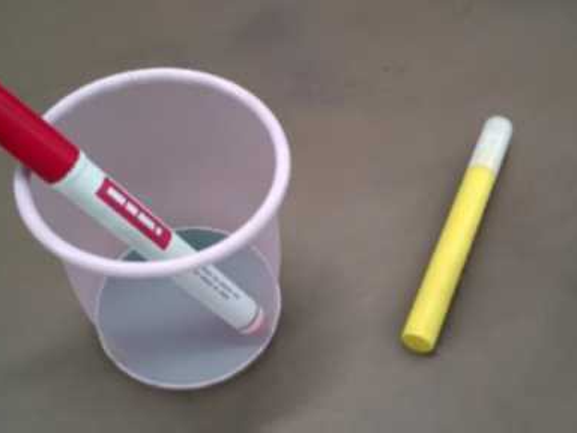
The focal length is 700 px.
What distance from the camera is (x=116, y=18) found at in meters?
0.427

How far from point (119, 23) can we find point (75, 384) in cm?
23.0

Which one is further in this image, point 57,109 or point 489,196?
point 489,196

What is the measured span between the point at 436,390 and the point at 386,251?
7.0cm

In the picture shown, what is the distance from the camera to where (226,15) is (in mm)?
431

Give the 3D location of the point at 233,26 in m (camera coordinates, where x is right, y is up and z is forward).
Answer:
(-0.033, 0.115, 0.425)

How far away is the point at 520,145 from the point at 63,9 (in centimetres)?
28.2

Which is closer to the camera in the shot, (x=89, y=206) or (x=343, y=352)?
(x=89, y=206)

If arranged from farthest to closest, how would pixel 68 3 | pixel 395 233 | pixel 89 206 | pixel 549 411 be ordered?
pixel 68 3 → pixel 395 233 → pixel 549 411 → pixel 89 206

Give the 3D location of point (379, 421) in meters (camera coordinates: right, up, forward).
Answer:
(0.036, -0.082, 0.278)

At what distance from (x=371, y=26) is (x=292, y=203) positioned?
0.484ft

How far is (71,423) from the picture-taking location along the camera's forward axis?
0.277 m

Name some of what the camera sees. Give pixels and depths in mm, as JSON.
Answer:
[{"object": "white marker", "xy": [108, 199], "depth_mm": 237}, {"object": "yellow highlighter", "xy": [431, 302], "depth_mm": 295}]

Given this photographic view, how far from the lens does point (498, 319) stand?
1.004 ft

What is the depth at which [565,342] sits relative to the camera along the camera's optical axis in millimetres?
300

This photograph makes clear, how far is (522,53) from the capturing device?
0.415 meters

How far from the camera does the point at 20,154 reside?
21.9 cm

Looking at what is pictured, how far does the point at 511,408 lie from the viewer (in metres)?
0.282
